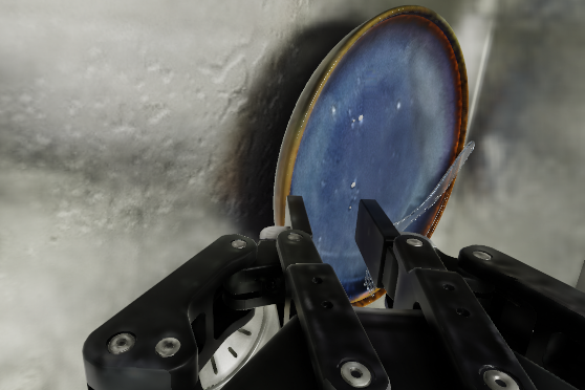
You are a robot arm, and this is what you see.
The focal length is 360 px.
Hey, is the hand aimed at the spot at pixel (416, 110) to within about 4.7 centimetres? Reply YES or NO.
NO
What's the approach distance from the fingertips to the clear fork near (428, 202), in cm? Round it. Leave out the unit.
14
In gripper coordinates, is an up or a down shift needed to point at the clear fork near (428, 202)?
down
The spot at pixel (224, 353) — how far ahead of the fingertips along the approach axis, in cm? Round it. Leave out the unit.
6
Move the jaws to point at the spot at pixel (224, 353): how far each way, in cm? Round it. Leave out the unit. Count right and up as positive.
-6, -14
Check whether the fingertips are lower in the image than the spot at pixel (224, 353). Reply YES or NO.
NO
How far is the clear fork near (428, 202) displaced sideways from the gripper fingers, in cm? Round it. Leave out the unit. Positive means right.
+11
